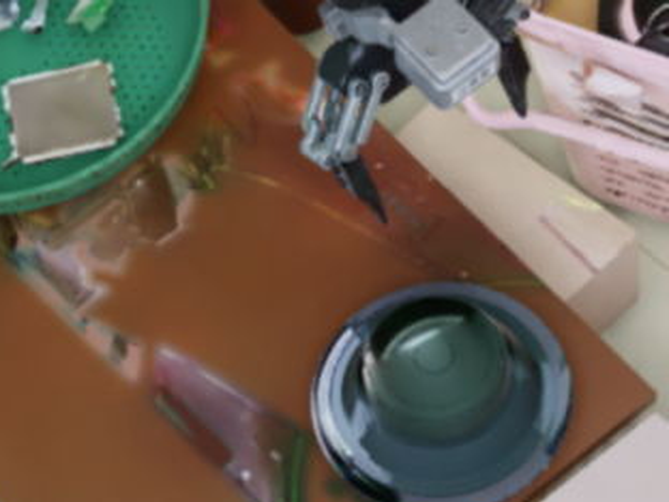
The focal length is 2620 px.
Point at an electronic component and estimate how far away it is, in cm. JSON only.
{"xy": [91, 13], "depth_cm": 173.0}
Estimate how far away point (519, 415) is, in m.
1.54
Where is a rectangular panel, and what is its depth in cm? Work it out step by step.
Pixel: (50, 127)
Edge pixels: (10, 123), (115, 101)
Size in pixels = √((115 − 10)² + (123 − 101)²) = 107 px
Actual size ≈ 7.0 cm
Depth = focal length × actual size ÷ size in pixels = 2620 × 7.0 ÷ 107 = 171.4 cm
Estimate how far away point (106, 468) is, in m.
1.60
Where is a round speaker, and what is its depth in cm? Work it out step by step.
Pixel: (438, 421)
Edge pixels: (311, 399), (572, 399)
Size in pixels = 572 − 311 = 261 px
Actual size ≈ 15.6 cm
Depth = focal length × actual size ÷ size in pixels = 2620 × 15.6 ÷ 261 = 156.6 cm
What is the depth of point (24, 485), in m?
1.60
